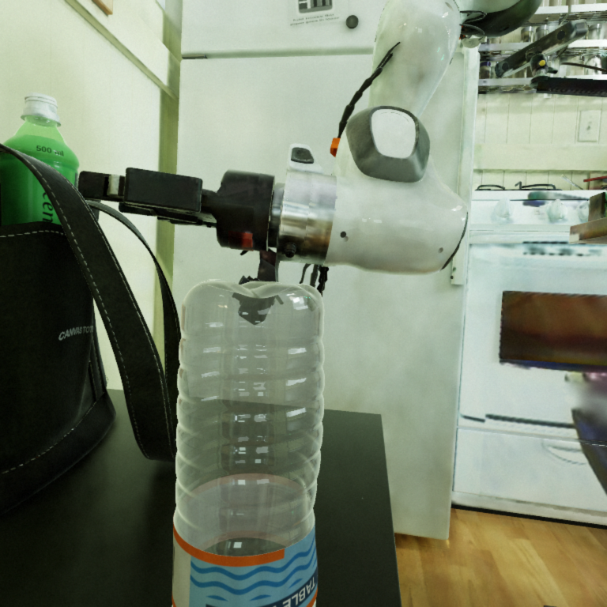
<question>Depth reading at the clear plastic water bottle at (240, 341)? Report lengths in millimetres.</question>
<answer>Approx. 154mm.</answer>
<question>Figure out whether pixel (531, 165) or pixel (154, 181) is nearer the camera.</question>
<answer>Pixel (154, 181).</answer>
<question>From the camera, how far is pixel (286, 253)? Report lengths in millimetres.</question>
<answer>Approx. 387mm.</answer>
